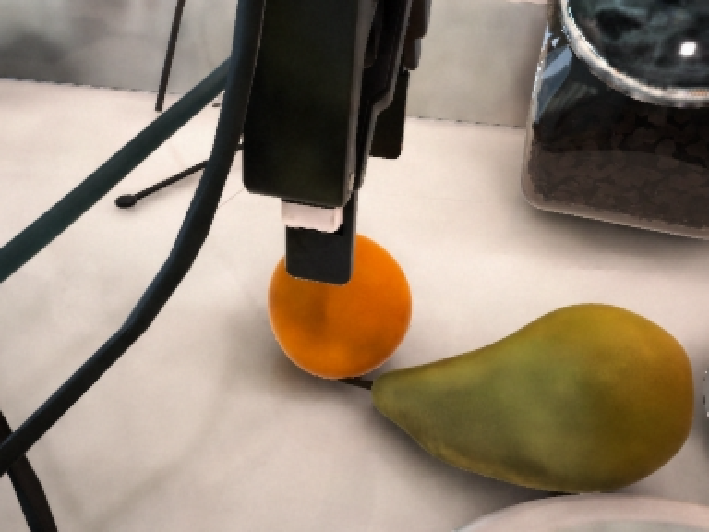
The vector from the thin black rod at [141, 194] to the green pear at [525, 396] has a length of 30 cm.
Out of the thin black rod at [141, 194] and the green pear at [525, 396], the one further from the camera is the thin black rod.
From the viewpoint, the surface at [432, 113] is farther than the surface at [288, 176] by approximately 43 cm.
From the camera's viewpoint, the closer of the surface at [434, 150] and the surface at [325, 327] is the surface at [325, 327].
